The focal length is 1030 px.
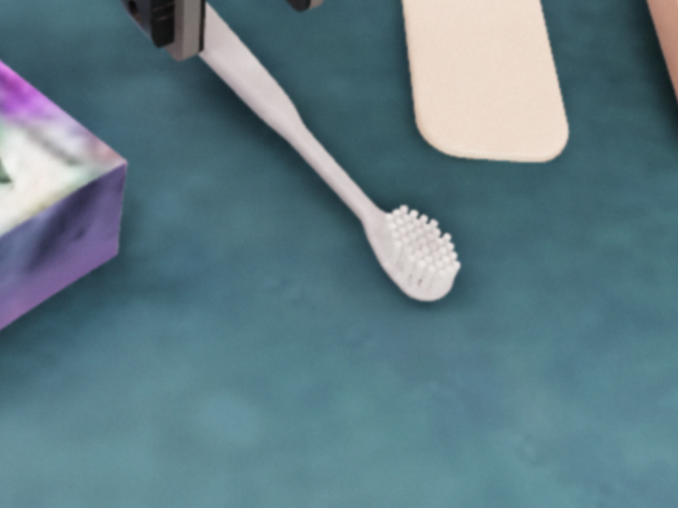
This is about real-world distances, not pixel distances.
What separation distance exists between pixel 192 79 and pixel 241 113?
19 millimetres

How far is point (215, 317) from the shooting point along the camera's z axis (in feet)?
0.895

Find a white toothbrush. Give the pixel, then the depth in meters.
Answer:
[402,246], 0.279 meters

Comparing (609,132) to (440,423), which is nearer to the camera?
(440,423)

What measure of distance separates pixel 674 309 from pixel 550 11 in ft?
0.413

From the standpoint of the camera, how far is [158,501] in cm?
24.5

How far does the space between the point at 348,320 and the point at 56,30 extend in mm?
126

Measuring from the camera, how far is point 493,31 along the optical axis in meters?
0.345

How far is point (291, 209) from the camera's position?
295mm

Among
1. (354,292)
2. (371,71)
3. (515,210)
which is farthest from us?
(371,71)

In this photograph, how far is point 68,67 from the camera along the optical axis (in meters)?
0.312

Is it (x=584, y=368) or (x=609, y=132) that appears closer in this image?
(x=584, y=368)

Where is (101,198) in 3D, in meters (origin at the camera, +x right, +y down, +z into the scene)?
(-0.054, -0.013, 0.249)

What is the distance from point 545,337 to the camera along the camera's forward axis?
284 mm

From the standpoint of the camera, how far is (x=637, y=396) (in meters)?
0.277

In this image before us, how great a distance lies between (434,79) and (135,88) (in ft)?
0.297

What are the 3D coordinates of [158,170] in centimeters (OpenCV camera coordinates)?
(-4.9, -2.3, 29.6)

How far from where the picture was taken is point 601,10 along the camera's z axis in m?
0.367
